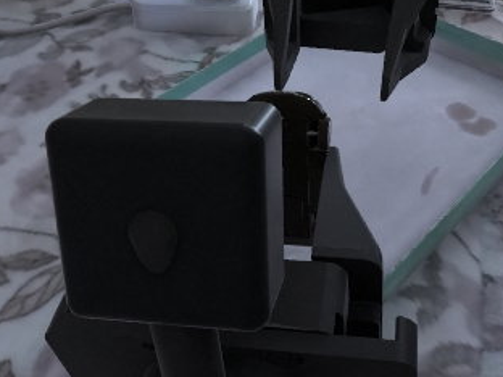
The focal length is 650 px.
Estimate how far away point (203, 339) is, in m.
0.136
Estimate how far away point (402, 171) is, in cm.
48.7
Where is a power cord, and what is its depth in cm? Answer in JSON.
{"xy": [65, 21], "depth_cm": 64.8}
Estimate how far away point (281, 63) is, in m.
0.316
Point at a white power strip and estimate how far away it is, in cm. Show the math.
Pixel: (184, 7)
Edge pixels: (130, 4), (257, 8)
Size in the image = sqrt((257 - 130)**2 + (8 - 4)**2) = 127 px
True size ~ 12.2 cm
Depth = focal length * true size / size in the image = 650 * 12.2 / 127 = 62.4 cm
